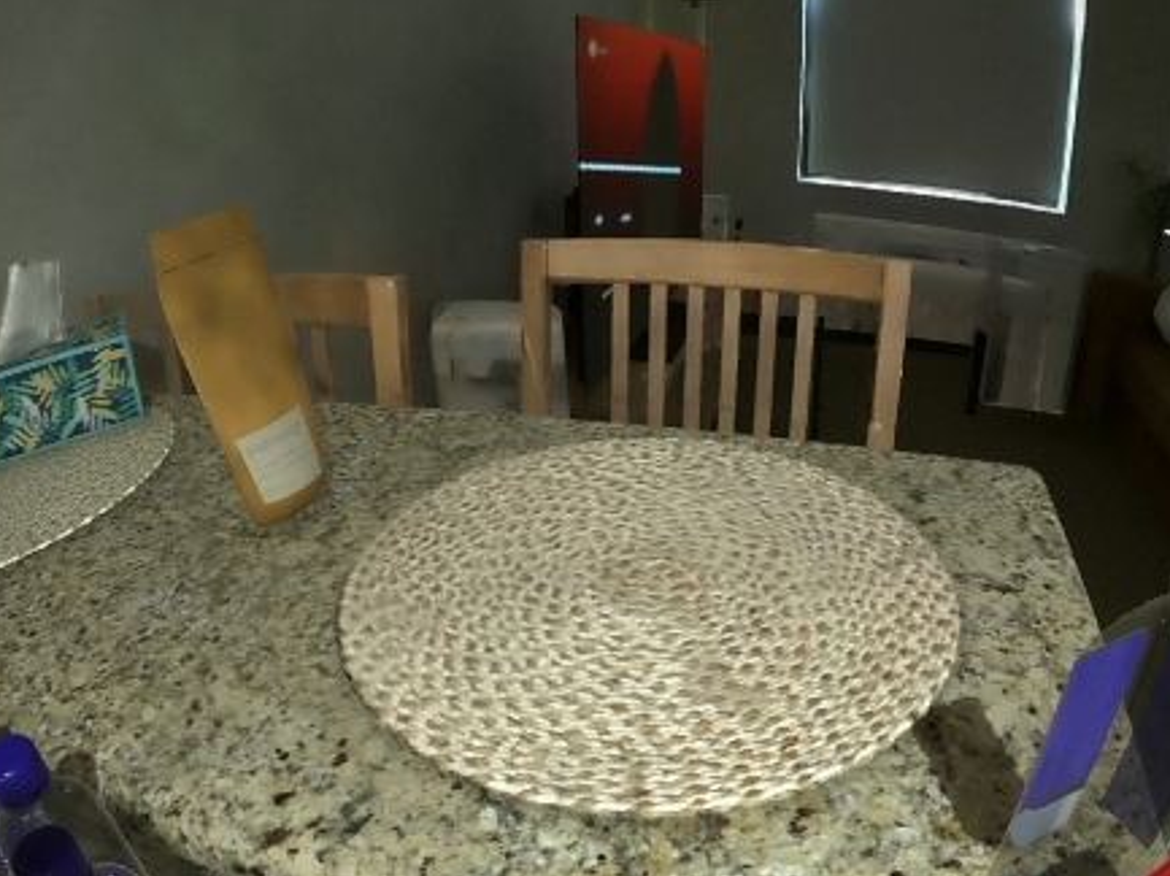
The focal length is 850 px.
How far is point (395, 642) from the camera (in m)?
0.46
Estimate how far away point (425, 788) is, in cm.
37.0
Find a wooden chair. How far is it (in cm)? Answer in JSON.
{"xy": [633, 266], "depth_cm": 98.8}
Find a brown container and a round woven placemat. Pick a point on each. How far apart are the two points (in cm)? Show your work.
Brown container: at (260, 379), depth ≈ 54.7 cm
Round woven placemat: at (541, 593), depth ≈ 49.8 cm
Difference in the image plane ≈ 25.5 cm
Depth difference = 54.7 − 49.8 = 4.9 cm
Straight-line distance = √(difference in the image plane² + depth difference²) = √(25.5² + 4.9²) = 26.0 cm
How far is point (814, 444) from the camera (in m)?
0.69
